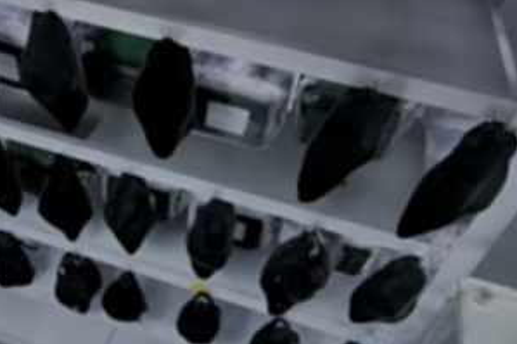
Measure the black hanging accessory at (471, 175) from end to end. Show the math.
True span ≈ 31.6 cm
Endpoints: (409, 238), (514, 133)
Span in the image = √((514 - 409)² + (238 - 133)²) = 148 px
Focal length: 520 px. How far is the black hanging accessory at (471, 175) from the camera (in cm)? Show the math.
Distance = focal length · true span / span in the image = 520 · 31.6 / 148 = 111.0 cm
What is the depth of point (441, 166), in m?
1.098
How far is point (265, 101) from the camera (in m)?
1.421
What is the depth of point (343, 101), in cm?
111.7
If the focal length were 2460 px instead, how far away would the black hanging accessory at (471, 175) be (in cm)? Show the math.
Distance = focal length · true span / span in the image = 2460 · 31.6 / 148 = 525.2 cm
